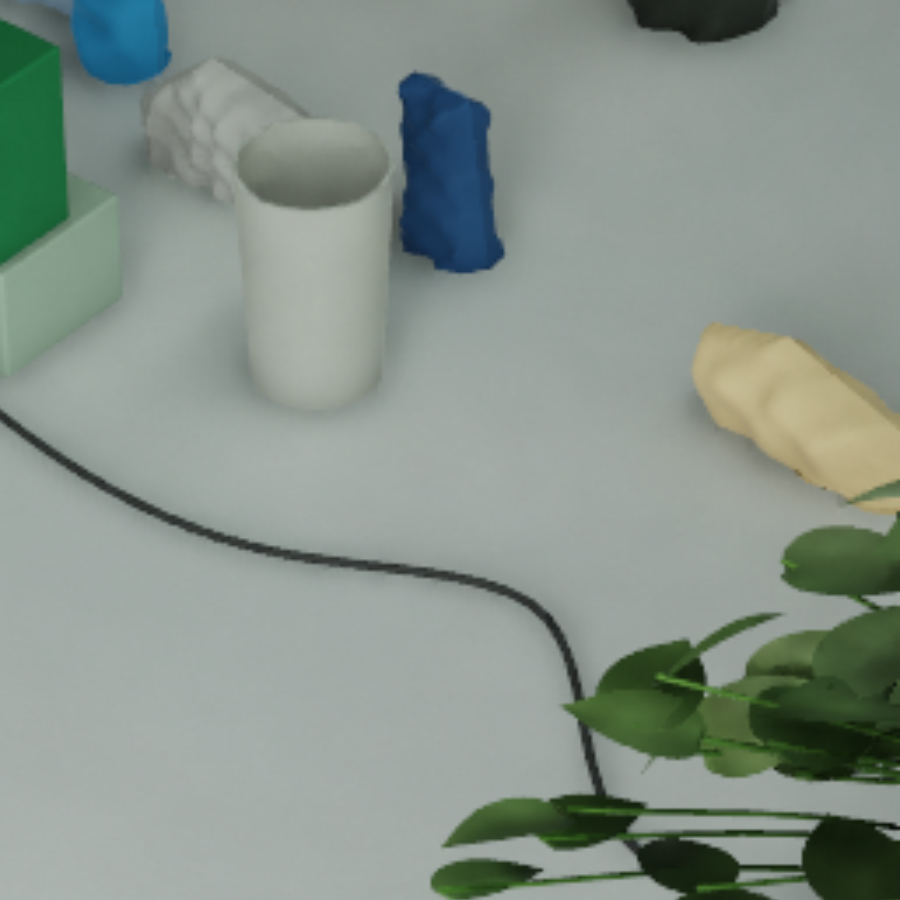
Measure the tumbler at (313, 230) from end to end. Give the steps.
Actual span ≈ 13.2 cm
Edge pixels: (313, 116), (313, 409)
Apparent span = 409 - 116 = 293 px
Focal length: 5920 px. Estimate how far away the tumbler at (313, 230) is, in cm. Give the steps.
Distance from the camera = focal length * actual span / apparent span = 5920 * 13.2 / 293 = 266.7 cm
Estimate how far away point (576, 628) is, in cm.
254.2
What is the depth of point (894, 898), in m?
2.129
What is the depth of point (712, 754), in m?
2.188
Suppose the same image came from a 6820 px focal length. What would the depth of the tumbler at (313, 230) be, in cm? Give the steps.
Distance from the camera = focal length * actual span / apparent span = 6820 * 13.2 / 293 = 307.2 cm
